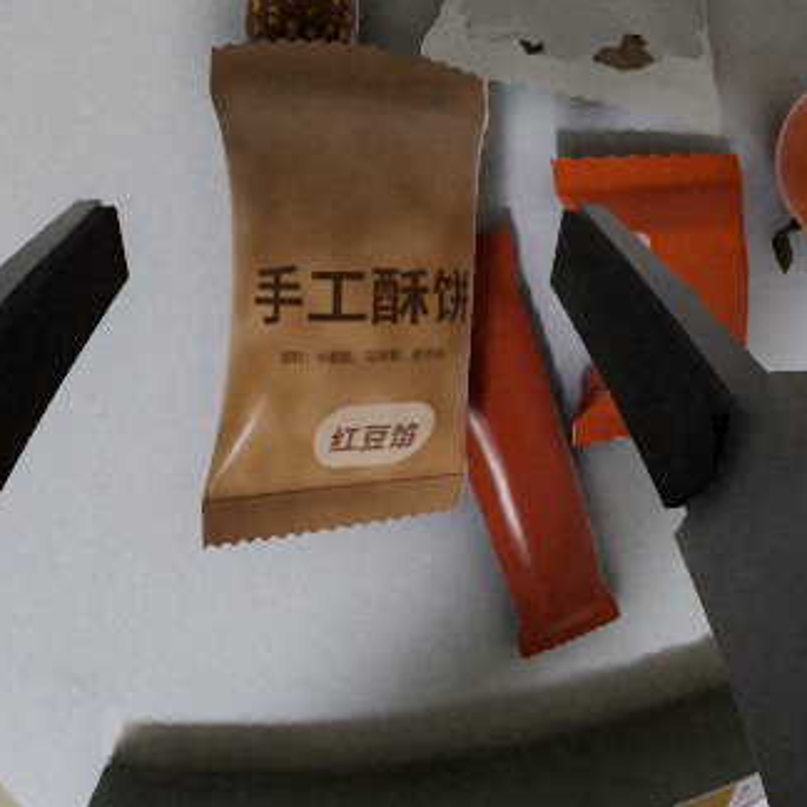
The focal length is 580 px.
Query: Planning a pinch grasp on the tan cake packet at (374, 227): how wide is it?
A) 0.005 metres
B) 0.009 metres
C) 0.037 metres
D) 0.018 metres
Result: C
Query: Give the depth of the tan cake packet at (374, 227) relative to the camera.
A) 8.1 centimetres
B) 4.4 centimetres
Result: A
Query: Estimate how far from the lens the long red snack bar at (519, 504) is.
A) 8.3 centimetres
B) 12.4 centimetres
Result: B
